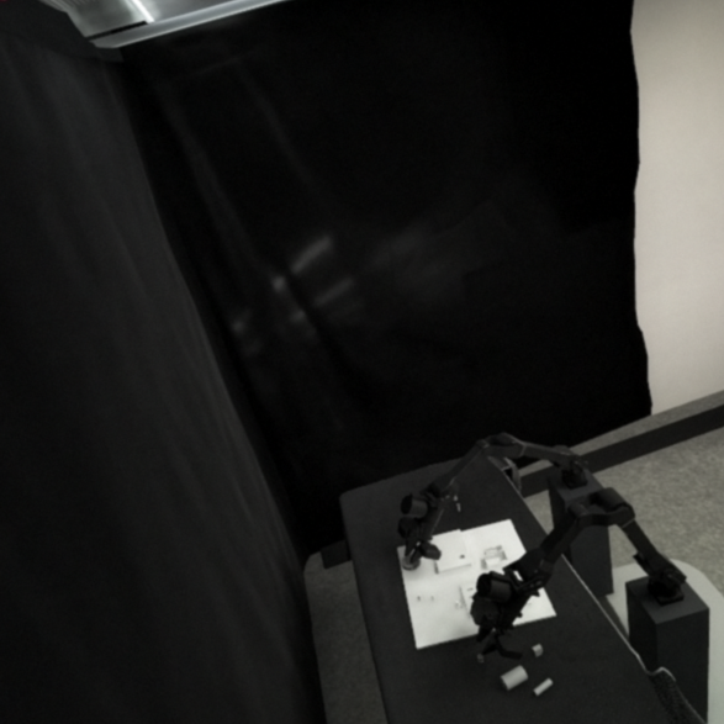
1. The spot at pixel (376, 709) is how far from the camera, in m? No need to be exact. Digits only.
2.2
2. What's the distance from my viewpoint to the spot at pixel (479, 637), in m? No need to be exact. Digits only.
1.4
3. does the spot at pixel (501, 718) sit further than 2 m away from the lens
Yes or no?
No
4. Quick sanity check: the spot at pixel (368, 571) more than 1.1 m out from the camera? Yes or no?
Yes
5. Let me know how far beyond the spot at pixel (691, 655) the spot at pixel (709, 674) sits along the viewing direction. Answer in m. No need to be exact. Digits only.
0.3
